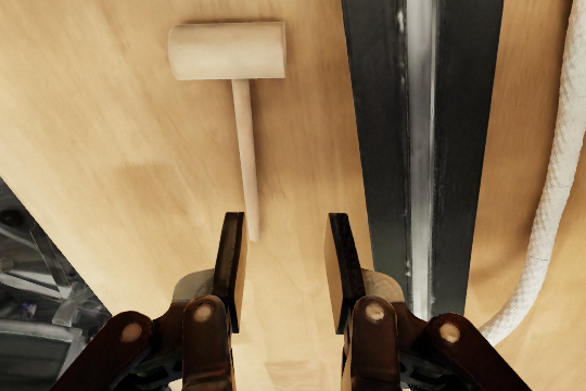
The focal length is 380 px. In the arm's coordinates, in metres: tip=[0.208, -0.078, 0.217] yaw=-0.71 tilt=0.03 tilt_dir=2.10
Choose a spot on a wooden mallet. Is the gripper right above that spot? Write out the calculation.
Wooden mallet: pixel (246, 43)
Where the gripper would land: (288, 85)
Error right in the image: about -0.023 m
Error up in the image: about 0.036 m
Image right, in the arm's axes = (cos(yaw), sin(yaw)) = (cos(-0.71), sin(-0.71)) = (0.758, -0.652)
Image up, in the arm's axes = (-sin(yaw), cos(yaw)) = (0.652, 0.758)
Move = error right * image right + error up * image up = -0.023 * (0.758, -0.652) + 0.036 * (0.652, 0.758) = (0.006, 0.042) m
New position = tip + move = (0.208, -0.078) + (0.006, 0.042) = (0.214, -0.036) m
Length of the move = sqrt(0.006^2 + 0.042^2) = 0.042 m
Lined up (within 0.02 m)? 0.042 >= 0.02, so no
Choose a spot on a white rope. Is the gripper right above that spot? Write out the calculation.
White rope: pixel (516, 308)
Where the gripper would land: (288, 85)
Error right in the image: about 0.192 m
Error up in the image: about -0.168 m
Image right, in the arm's axes = (cos(yaw), sin(yaw)) = (cos(-0.71), sin(-0.71)) = (0.758, -0.652)
Image up, in the arm's axes = (-sin(yaw), cos(yaw)) = (0.652, 0.758)
Move = error right * image right + error up * image up = 0.192 * (0.758, -0.652) + (-0.168) * (0.652, 0.758) = (0.036, -0.253) m
New position = tip + move = (0.208, -0.078) + (0.036, -0.253) = (0.244, -0.331) m
Length of the move = sqrt(0.036^2 + (-0.253)^2) = 0.256 m
Lined up (within 0.02 m)? 0.256 >= 0.02, so no
